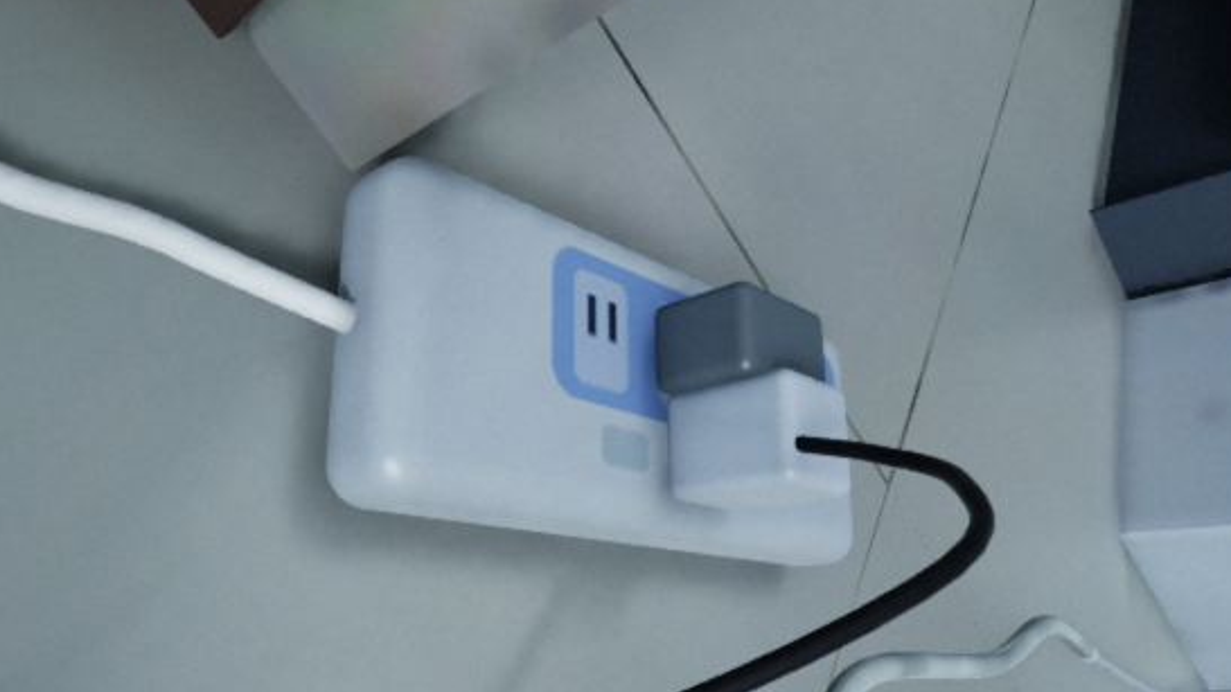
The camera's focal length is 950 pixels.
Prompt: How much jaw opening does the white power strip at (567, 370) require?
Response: That'd be about 80 millimetres.

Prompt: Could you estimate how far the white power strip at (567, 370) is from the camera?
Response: Around 236 millimetres.

